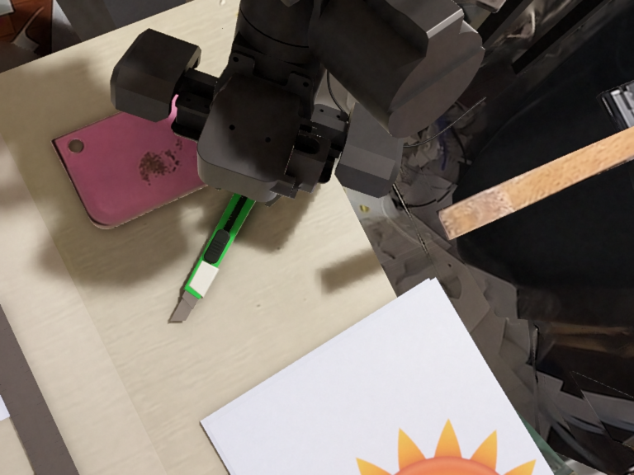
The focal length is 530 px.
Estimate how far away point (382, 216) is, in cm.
120.2
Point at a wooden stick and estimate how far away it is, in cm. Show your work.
Position in the image: (491, 203)
Endpoints: (534, 169), (546, 196)
Span in pixels = √((546 − 534)² + (196 − 169)²) = 30 px
Real span ≈ 2.0 cm
Depth = focal length × real span ÷ span in pixels = 530 × 2.0 ÷ 30 = 35.3 cm
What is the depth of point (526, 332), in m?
1.173
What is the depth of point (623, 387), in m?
1.321
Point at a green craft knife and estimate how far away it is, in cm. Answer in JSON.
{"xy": [234, 209], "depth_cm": 42.7}
